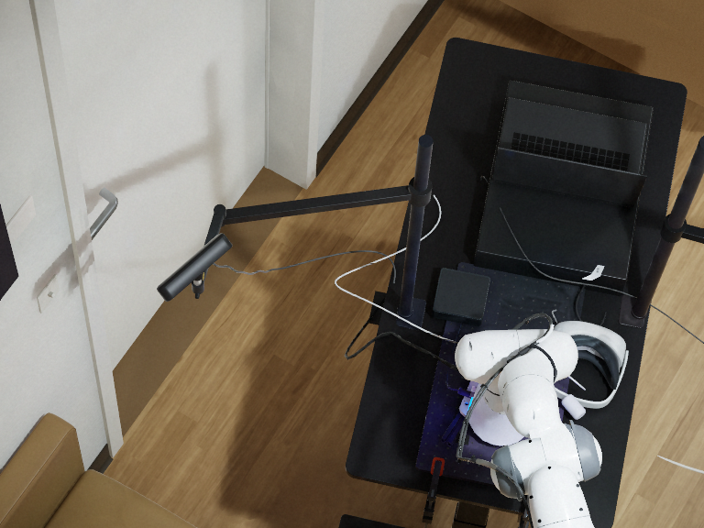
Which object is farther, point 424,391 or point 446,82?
point 446,82

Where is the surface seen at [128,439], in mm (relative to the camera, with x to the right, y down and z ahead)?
(-589, 463, 5267)

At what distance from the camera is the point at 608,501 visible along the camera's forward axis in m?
4.455

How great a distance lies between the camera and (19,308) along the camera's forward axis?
4.091m

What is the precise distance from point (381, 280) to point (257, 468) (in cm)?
65.1

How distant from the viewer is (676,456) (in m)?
5.311

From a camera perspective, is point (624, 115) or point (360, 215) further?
point (360, 215)

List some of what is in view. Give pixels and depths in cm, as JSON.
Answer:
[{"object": "headset", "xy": [588, 335], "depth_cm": 453.6}, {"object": "laptop", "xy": [598, 146], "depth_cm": 474.8}, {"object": "small computer", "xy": [452, 285], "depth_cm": 462.9}]

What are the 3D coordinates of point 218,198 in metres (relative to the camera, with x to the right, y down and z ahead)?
(-0.362, -0.178, 5.417)

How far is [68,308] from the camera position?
14.306 feet

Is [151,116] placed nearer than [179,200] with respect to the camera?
Yes

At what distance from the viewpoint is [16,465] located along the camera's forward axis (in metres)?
4.490

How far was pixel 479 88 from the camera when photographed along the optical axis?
16.189 feet

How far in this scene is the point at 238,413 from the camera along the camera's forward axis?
5314 millimetres

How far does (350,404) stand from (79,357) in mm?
982

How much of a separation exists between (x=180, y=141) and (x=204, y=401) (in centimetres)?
79.7

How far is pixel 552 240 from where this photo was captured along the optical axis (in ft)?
15.252

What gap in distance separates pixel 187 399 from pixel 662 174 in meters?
1.410
